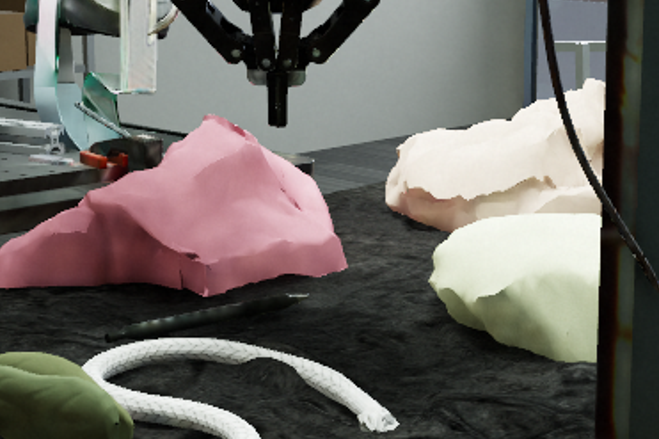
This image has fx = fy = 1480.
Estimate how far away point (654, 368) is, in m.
0.65
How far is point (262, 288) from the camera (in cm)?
99.9
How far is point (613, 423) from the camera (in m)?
0.65
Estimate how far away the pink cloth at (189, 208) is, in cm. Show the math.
True span ≈ 22.5 cm
Opposite edges: (9, 241), (316, 186)
Span in the image = √((316 - 9)² + (241 - 186)²) = 312 px
Distance from the camera = focal length · true span / span in the image = 1480 · 22.5 / 312 = 106.7 cm
